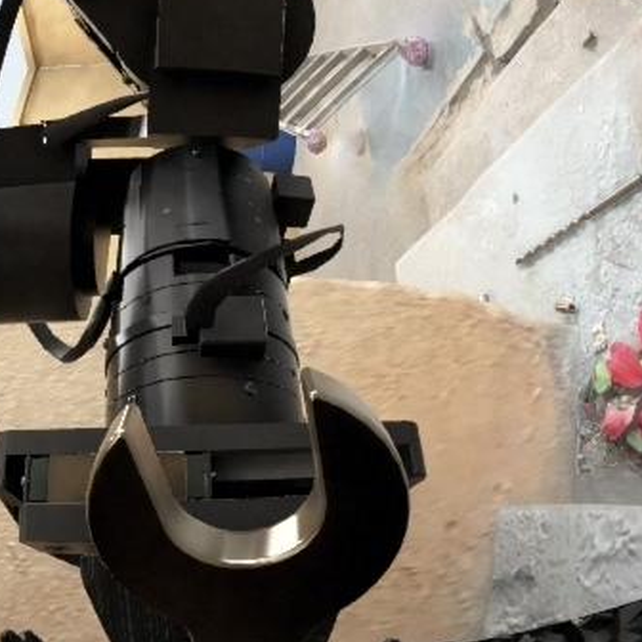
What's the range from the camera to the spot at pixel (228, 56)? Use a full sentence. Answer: Judging by eye, the spot at pixel (228, 56) is 11.2 cm from the camera.
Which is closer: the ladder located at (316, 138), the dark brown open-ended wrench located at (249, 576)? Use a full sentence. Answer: The nearer to the camera, of the ladder located at (316, 138) and the dark brown open-ended wrench located at (249, 576), is the dark brown open-ended wrench.
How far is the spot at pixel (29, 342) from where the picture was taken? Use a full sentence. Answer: The depth of the spot at pixel (29, 342) is 28.7 cm.
